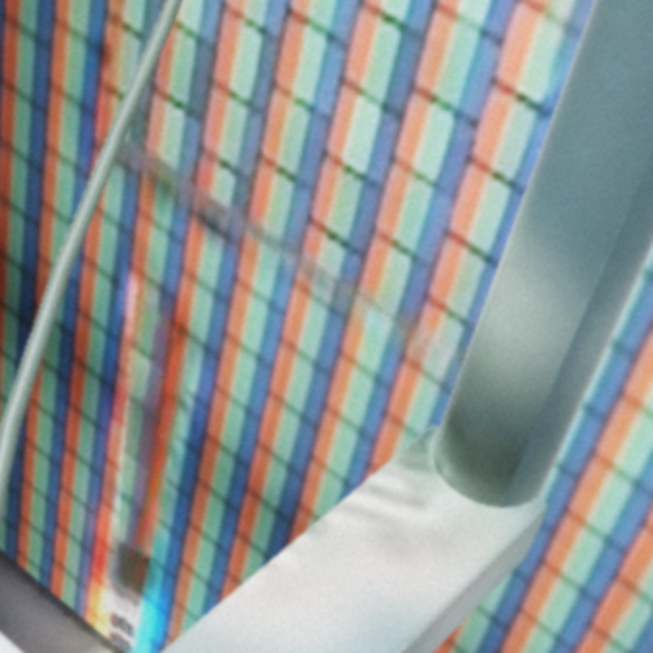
The z-distance from the camera to pixel 349,140 is 756 millimetres.
The depth of pixel 435,281 is 763 millimetres.
The segment joining pixel 349,140 and pixel 535,264 has a length of 437 millimetres.
Between pixel 535,264 and pixel 283,175, the object deeper in the scene is pixel 283,175.
Along the camera's viewing axis, pixel 90,518 is 1097 millimetres out.
From the camera's viewpoint, the closer of pixel 388,214 and pixel 394,498 is pixel 394,498.
